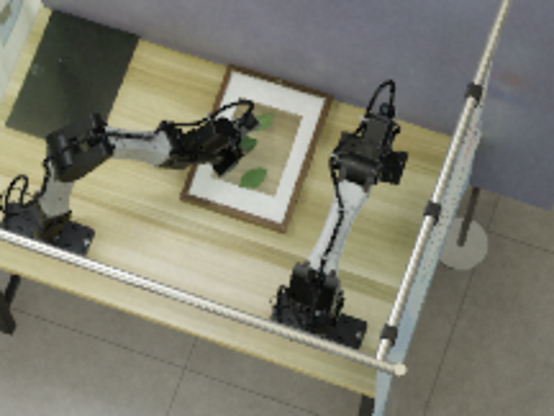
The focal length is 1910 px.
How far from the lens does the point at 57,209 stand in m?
3.948

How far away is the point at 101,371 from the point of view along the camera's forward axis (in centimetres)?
478.6

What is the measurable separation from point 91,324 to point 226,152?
1.006 meters

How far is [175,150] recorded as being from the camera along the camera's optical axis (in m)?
3.891

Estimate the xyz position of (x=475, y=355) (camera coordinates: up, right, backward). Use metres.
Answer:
(-0.369, 0.497, -4.804)

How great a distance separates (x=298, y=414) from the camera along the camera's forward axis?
475.0 cm

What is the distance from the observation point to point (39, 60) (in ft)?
13.969

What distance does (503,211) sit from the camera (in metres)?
4.934

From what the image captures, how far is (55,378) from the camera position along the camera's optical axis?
4.778 meters

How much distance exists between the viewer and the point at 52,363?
479.2 cm

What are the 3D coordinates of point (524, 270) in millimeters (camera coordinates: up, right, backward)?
(-160, 626, -4881)
